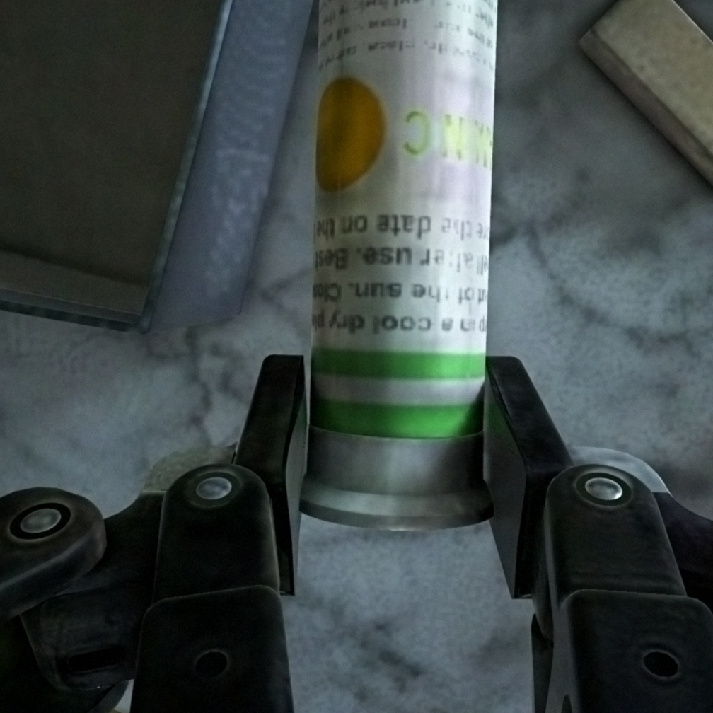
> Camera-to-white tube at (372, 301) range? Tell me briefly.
10.8 cm or so.
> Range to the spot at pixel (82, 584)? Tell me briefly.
The depth is 8.0 cm.
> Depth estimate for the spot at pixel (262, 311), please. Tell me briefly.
About 25.7 cm.
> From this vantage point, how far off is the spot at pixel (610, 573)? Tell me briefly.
Roughly 7.2 cm from the viewpoint.
